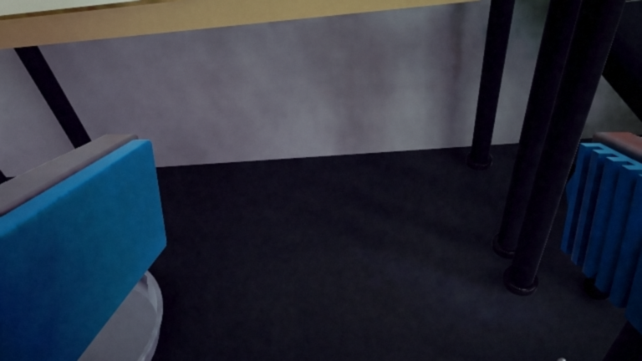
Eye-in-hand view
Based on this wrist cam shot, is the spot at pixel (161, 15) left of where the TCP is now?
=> Yes.
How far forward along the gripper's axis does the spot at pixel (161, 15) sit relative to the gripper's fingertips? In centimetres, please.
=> 17.8
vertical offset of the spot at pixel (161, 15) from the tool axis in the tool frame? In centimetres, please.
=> 3.1 up
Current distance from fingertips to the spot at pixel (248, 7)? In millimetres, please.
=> 188
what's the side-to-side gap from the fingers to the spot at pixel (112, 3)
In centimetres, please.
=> 12.5 to the left
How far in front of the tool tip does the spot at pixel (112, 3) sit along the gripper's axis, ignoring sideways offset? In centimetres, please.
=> 17.3
